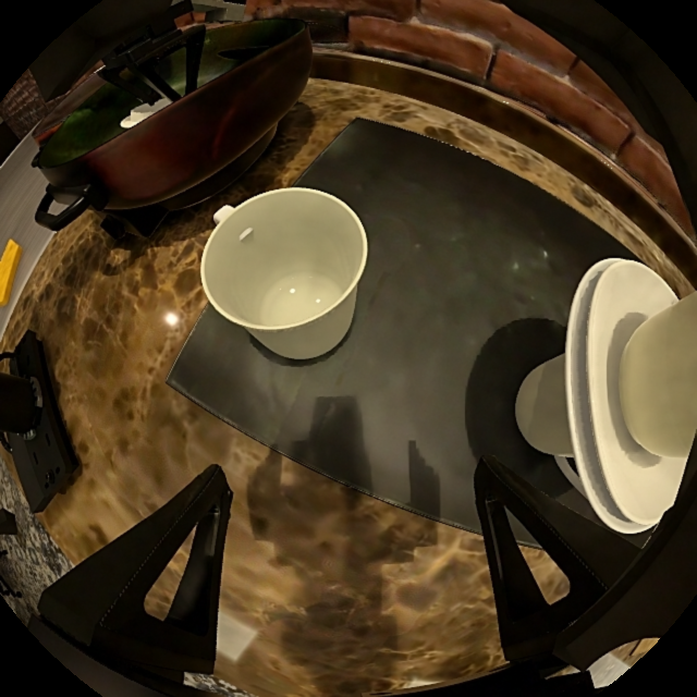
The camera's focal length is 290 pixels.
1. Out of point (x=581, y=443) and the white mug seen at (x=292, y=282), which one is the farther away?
white mug seen at (x=292, y=282)
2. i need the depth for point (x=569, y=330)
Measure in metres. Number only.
0.104
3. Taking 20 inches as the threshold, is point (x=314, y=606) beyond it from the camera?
no
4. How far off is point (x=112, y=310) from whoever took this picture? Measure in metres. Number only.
0.243
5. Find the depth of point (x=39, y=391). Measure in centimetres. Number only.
18.7
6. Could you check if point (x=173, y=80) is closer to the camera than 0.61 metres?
yes
